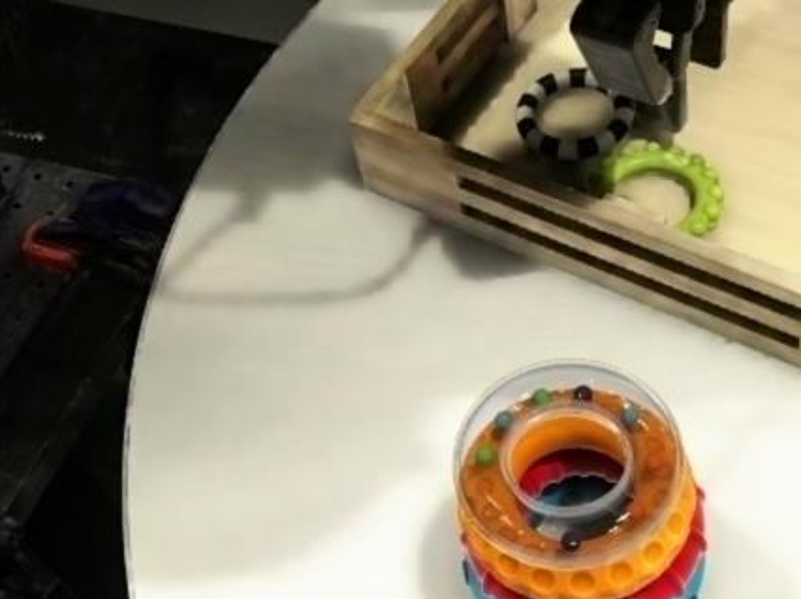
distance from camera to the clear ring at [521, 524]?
46.2 centimetres

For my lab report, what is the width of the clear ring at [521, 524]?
8.2 centimetres

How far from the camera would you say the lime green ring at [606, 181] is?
65.9 centimetres

